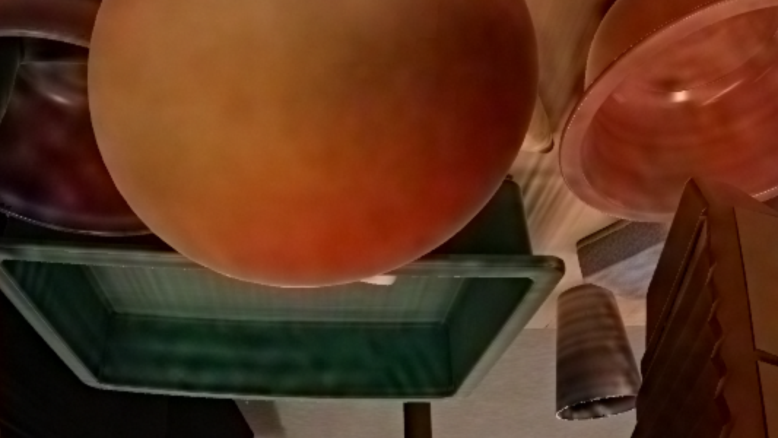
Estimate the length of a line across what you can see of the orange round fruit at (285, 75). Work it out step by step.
Real size ≈ 6.7 cm
Edge pixels: (87, 75), (540, 75)
Size in pixels = 540 - 87 = 453 px
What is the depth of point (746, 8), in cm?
21.4
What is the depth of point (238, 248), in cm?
10.0
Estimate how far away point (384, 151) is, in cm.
9.0
